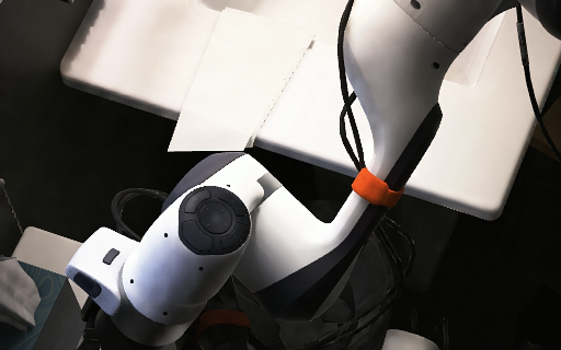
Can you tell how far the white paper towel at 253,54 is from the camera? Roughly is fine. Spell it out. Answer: Seven feet.
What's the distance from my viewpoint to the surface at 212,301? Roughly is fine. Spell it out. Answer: Six feet.
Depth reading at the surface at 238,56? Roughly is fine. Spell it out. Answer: Seven feet.
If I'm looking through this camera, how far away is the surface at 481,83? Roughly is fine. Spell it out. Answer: Seven feet.
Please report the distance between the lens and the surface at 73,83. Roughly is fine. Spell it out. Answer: Seven feet.
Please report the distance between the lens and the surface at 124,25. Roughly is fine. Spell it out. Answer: Seven feet.
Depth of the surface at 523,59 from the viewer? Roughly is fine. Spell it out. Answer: Seven feet.
